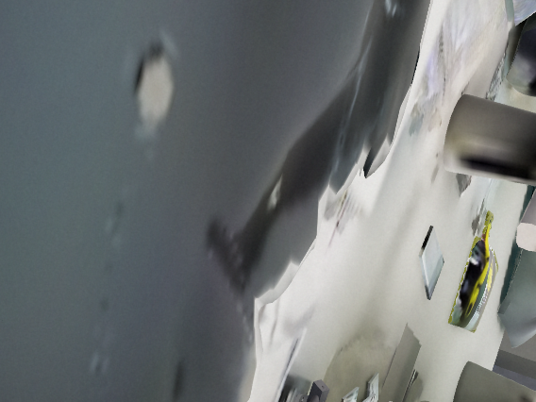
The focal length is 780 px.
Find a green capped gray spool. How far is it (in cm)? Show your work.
Pixel: (497, 130)
Opposite edges: (492, 178), (512, 106)
Size in pixels = sqrt((512 - 492)**2 + (178 - 106)**2) = 75 px
Actual size ~ 5.7 cm
Distance = focal length * actual size / size in pixels = 780 * 5.7 / 75 = 59.3 cm
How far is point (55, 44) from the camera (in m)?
0.181
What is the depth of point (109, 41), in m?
0.197
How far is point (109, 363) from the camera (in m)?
0.235
